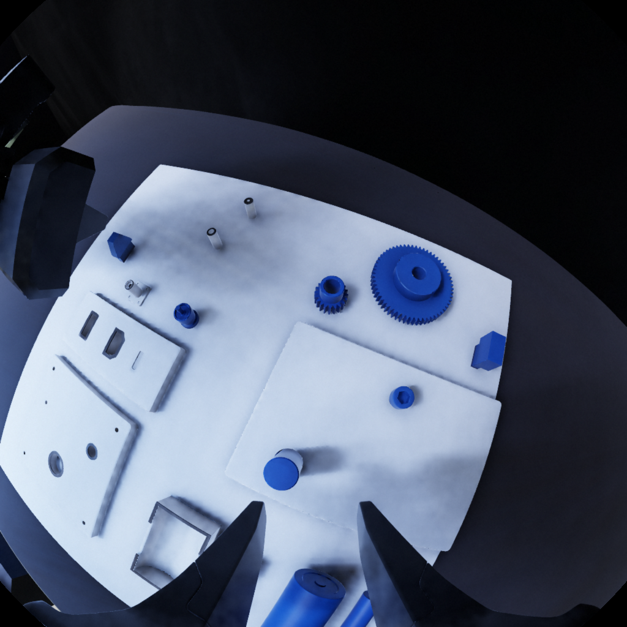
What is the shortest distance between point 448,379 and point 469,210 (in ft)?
0.577

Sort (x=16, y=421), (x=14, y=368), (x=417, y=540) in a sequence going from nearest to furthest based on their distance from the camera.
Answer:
1. (x=417, y=540)
2. (x=16, y=421)
3. (x=14, y=368)

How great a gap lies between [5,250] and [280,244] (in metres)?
0.184

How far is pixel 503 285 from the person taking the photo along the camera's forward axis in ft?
0.670

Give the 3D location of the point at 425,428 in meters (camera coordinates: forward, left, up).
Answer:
(0.151, -0.067, -0.069)

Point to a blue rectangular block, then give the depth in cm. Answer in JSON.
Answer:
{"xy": [491, 351], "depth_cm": 15.6}

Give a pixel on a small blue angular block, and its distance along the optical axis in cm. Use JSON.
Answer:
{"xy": [122, 251], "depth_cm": 20.3}

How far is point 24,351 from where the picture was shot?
18.4cm

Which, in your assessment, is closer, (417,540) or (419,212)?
(417,540)

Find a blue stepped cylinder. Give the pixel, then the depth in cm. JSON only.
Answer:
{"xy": [183, 309], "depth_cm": 18.0}

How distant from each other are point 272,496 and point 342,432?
55 mm

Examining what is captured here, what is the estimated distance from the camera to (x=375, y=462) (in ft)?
0.474

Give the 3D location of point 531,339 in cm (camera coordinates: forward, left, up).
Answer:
(19.2, -18.7, -2.2)

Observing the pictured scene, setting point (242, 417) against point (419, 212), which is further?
point (419, 212)

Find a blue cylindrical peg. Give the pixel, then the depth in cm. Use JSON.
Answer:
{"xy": [283, 477], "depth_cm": 11.1}

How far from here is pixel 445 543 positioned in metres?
0.121

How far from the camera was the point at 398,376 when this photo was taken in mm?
164

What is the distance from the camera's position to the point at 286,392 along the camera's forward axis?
6.31 inches

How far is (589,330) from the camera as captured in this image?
0.638 ft

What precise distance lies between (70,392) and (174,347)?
0.105 m

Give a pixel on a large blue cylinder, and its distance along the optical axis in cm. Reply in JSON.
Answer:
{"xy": [317, 607], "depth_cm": 9.4}

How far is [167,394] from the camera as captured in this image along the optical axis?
17.1 centimetres
